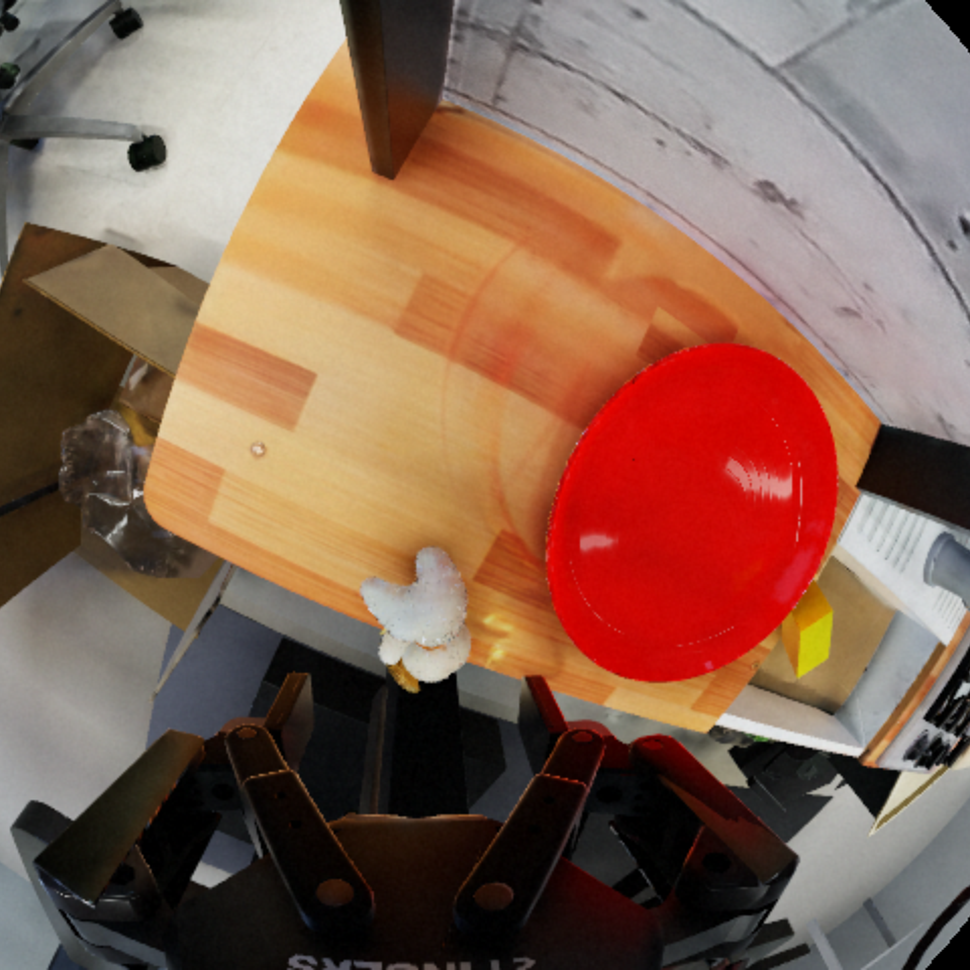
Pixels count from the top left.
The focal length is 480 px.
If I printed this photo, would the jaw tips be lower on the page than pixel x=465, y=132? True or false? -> true
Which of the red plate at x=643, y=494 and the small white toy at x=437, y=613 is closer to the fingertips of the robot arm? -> the small white toy
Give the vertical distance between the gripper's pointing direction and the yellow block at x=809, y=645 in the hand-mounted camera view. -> down: 29 mm
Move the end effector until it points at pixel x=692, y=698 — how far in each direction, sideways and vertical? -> right: 181 mm, then down: 78 mm
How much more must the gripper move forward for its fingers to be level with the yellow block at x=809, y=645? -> 49 mm
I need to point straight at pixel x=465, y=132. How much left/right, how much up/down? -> right: 22 mm, then up: 228 mm
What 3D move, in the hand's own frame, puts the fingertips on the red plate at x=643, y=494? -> right: 110 mm, then up: 61 mm, then forward: 66 mm
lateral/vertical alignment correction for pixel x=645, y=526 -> right: 114 mm, then up: 45 mm
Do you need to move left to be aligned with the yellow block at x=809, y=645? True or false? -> false
